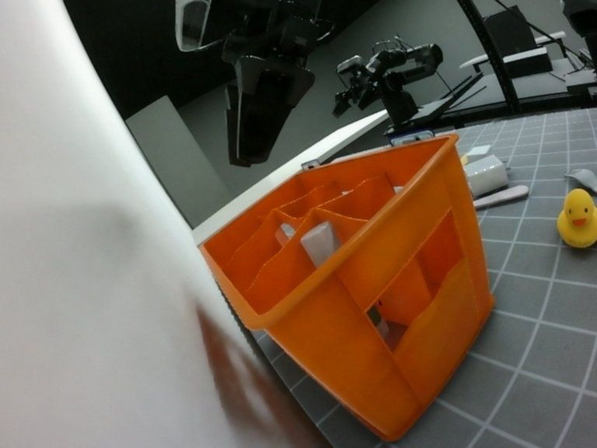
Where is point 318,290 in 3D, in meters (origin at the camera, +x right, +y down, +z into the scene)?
(0.006, 0.021, 0.080)

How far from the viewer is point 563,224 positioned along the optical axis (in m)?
0.13

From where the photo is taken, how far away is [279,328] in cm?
7.5

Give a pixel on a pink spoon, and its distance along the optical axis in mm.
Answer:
(480, 202), 248 mm

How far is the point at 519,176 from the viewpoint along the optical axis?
0.24 m

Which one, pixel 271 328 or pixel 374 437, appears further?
pixel 374 437

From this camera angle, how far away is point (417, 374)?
0.357ft

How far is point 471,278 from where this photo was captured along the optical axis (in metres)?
0.13

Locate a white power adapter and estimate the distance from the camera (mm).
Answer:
(487, 180), 253 mm

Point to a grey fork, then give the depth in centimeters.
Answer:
(584, 179), 14.4 centimeters

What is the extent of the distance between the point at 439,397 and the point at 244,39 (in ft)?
0.93

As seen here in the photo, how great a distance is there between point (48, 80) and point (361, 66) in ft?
2.21

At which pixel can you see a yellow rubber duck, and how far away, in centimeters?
[584,232], 11.1 centimeters

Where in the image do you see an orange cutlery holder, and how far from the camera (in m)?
(396, 246), 0.094 m

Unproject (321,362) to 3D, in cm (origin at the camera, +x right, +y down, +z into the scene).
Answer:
(0.8, 4.9, 8.2)

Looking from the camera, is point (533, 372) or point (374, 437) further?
point (374, 437)

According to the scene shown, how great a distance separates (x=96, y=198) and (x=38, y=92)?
85 mm

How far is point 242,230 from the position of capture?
0.26m

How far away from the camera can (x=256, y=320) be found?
2.86 inches

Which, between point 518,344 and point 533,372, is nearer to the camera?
point 533,372

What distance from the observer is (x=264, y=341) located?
10.68 inches

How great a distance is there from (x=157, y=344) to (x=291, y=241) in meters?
0.09
